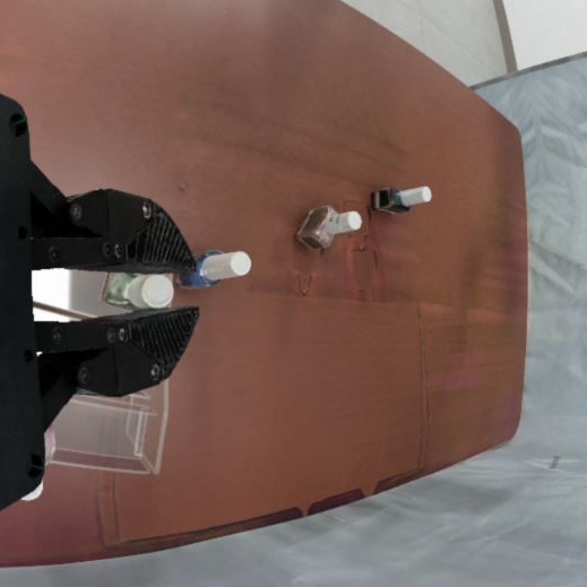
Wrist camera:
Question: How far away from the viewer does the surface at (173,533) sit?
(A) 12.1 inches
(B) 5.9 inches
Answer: A

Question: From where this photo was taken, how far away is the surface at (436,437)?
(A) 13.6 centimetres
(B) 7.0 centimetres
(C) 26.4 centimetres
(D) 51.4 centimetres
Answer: D

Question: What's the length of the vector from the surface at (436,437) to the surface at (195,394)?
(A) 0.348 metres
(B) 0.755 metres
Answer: A

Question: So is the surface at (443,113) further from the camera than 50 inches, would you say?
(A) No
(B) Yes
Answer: A

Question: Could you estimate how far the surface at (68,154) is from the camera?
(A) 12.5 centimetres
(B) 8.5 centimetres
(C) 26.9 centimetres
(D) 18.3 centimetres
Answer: C

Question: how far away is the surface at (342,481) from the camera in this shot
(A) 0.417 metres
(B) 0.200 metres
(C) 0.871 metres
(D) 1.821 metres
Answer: A

